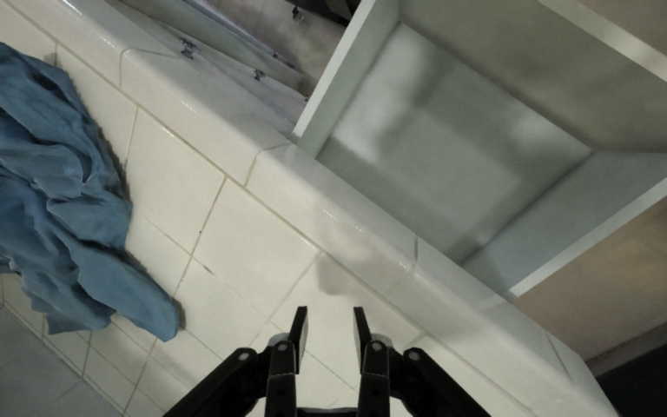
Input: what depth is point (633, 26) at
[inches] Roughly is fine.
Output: 28
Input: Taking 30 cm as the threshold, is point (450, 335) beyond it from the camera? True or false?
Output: False
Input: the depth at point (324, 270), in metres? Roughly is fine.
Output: 0.20
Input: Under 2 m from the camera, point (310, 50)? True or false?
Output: True
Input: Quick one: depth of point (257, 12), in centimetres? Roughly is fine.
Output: 101
